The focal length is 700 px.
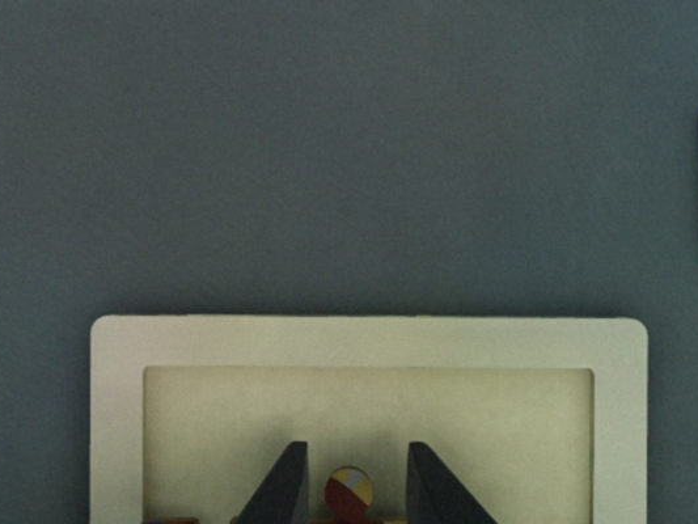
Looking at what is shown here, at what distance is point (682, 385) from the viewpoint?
0.145 meters

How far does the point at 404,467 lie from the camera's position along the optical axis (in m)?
0.141

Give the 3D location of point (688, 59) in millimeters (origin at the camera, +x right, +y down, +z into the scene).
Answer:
(70, -42, 144)

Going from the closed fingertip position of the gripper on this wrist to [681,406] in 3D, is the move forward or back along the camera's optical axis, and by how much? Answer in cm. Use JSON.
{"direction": "forward", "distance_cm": 1.8}

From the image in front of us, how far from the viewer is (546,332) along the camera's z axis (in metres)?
0.139

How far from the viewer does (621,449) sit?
0.139 metres

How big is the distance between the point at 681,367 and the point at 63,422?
12.8 cm

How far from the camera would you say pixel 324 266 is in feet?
0.472

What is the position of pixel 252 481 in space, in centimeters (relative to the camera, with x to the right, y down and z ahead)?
(-2.0, 4.4, 14.1)

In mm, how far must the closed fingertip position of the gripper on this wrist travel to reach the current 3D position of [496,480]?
32

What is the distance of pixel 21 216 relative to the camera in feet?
0.469

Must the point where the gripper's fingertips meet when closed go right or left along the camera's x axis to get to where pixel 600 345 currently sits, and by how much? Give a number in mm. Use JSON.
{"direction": "right", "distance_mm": 48}

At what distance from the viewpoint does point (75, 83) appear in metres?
0.143

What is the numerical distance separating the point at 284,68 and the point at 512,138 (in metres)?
0.049

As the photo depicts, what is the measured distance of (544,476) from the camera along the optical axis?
141mm

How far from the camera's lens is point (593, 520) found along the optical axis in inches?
5.46

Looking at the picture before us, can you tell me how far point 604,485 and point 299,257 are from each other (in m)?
0.076

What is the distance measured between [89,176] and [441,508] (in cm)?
9.7

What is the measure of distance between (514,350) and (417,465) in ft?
0.125

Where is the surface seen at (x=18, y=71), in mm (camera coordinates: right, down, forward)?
(-68, -39, 143)

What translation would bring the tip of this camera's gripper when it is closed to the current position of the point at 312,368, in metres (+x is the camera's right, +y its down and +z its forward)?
(-0.009, -0.016, 0.014)

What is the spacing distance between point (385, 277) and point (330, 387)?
2.5 cm
